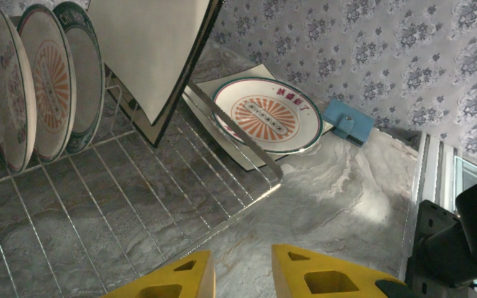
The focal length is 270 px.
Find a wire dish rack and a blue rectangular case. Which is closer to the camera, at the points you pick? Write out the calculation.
Wire dish rack: at (209, 236), depth ≈ 23.6 cm
Blue rectangular case: at (348, 116), depth ≈ 54.0 cm
Compare the depths: 23.6 < 54.0
Answer: wire dish rack
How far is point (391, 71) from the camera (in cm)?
56.3
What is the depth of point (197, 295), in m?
0.063
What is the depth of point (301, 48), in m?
0.635
